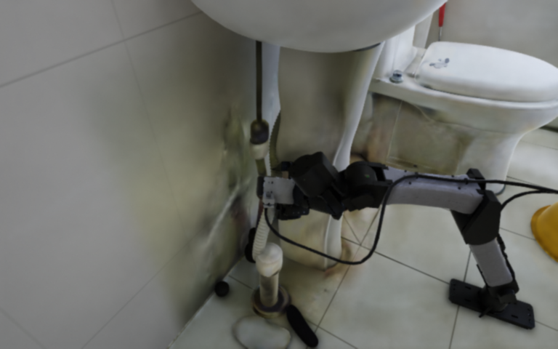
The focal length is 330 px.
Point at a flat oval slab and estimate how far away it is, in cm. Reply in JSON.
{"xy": [275, 336], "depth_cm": 83.7}
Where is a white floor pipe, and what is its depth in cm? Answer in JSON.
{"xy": [269, 291], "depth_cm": 84.1}
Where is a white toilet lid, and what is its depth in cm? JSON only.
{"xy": [503, 74], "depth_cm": 98.4}
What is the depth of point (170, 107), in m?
0.578
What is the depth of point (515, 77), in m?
0.972
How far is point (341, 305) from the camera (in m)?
0.905
